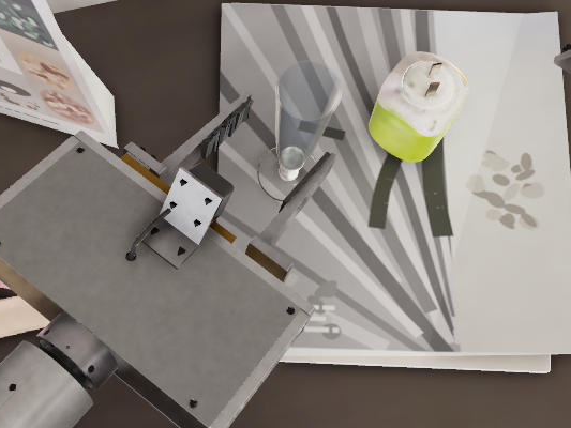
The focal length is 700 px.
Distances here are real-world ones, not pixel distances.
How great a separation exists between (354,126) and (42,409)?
1.056 ft

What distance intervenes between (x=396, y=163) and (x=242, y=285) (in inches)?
8.61

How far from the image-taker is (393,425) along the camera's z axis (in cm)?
49.1

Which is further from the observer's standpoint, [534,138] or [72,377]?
[534,138]

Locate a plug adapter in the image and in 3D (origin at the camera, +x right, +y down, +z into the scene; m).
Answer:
(410, 111), at (0.084, -0.069, 0.470)

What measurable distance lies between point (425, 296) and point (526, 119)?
0.16m

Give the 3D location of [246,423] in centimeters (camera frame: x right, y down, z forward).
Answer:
(-2.7, 14.6, 48.9)

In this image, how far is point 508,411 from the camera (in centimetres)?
49.6

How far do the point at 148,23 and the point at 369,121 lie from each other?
0.20 m

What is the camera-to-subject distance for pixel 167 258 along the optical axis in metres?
0.36

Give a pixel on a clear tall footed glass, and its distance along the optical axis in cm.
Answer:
(296,137), 43.3 cm

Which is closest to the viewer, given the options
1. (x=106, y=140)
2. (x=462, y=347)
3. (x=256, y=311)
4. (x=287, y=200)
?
(x=256, y=311)

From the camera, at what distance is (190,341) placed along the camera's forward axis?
1.126ft

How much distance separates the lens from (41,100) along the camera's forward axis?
499mm

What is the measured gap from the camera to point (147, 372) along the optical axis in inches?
13.07

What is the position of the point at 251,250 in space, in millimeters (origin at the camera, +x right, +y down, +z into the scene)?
(-19, 20, 385)

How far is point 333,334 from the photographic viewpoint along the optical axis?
19.67 inches

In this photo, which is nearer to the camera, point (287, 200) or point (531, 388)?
point (287, 200)

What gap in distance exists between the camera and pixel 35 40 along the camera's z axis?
1.338ft
